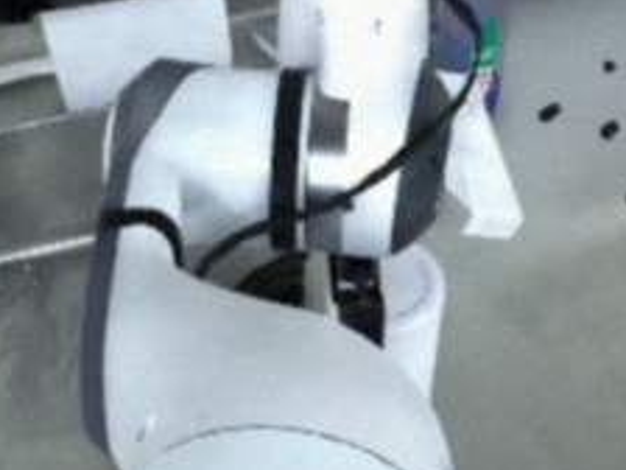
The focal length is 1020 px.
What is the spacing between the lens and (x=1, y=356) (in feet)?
4.391

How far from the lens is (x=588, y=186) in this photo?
1.171 meters

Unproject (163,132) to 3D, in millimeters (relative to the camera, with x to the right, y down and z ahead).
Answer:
(-74, -51, 498)

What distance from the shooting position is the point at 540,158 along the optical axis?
1195 millimetres

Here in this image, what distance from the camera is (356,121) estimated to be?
0.502 m

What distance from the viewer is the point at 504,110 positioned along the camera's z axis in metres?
1.238

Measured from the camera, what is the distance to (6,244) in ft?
4.595

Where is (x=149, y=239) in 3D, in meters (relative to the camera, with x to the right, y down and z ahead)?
(-0.069, 0.002, 0.426)

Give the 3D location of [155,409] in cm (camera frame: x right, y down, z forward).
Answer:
(-5.2, 5.6, 33.3)

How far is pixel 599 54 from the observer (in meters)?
1.289

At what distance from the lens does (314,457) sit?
292 millimetres

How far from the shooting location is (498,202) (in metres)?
0.658
